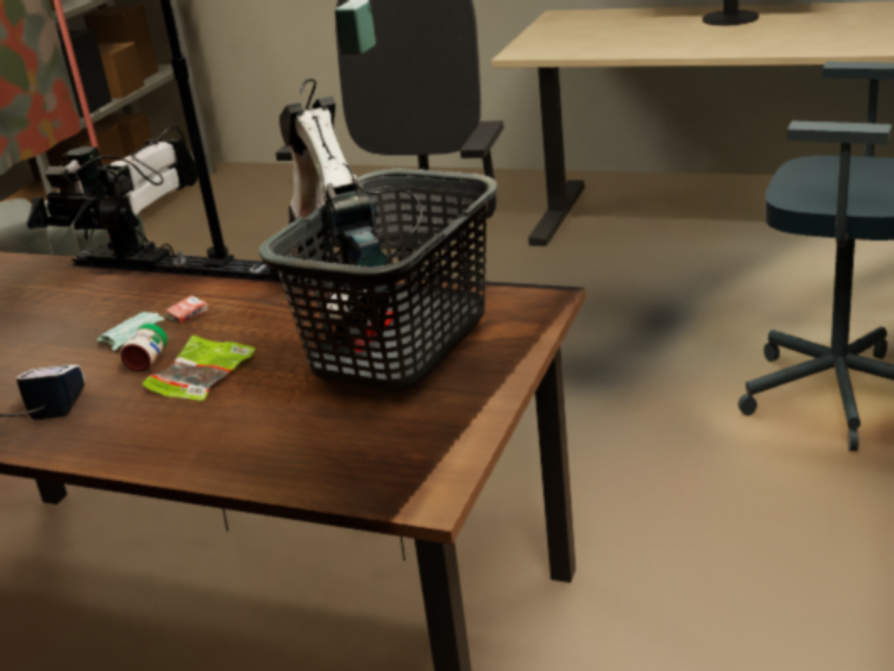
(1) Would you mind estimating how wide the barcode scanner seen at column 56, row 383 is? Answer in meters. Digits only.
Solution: 0.1
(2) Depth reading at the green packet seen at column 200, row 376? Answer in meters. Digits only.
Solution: 2.2
